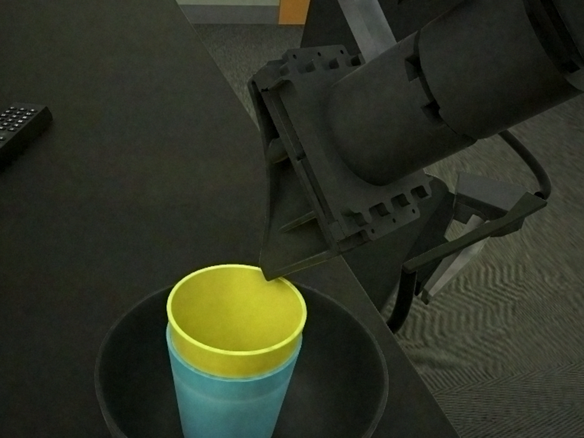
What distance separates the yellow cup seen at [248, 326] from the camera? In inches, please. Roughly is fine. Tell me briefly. Maybe 16 inches.
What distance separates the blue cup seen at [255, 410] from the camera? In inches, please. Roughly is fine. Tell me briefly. Maybe 15 inches.
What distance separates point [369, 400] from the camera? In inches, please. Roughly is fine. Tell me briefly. Maybe 16 inches.
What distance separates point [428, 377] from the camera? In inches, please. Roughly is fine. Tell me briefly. Maybe 59 inches.
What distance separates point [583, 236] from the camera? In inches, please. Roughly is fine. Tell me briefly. Maybe 83 inches.
